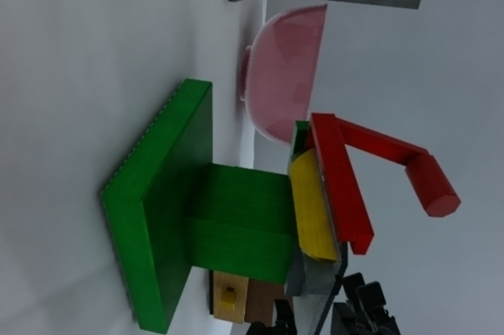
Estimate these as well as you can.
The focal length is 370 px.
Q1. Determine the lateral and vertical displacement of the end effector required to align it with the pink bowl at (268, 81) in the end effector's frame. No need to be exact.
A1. left 1 cm, up 15 cm

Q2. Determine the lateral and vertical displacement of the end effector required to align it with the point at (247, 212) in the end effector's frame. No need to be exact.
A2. left 3 cm, up 5 cm

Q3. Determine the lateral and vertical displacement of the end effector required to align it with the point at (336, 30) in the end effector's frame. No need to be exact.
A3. right 10 cm, up 25 cm

